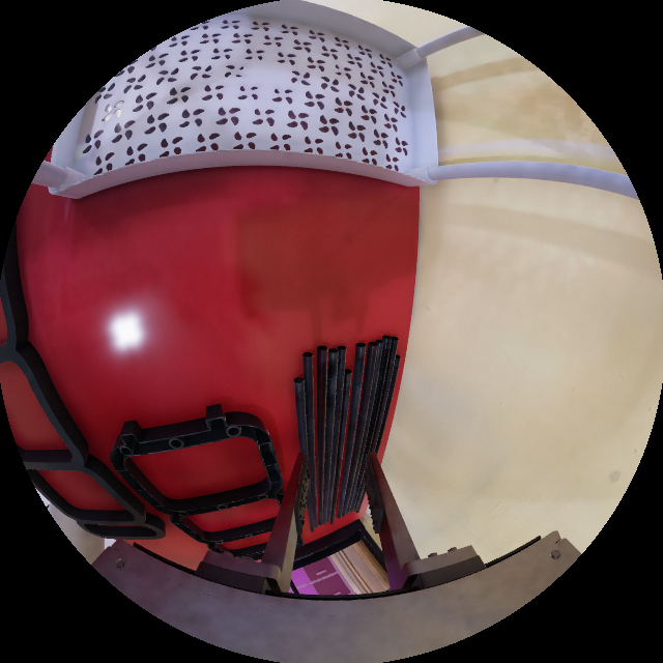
The z-distance from the camera to the white tray shelf near (421, 165) is 202 mm.
The z-distance from the camera to the black bar near (386, 413) is 339 mm.
The z-distance from the camera to point (387, 175) is 183 mm.
The z-distance from the camera to point (390, 401) is 329 mm.
The z-distance from the camera to point (406, 141) is 193 mm.
The z-distance from the camera to point (371, 396) is 305 mm.
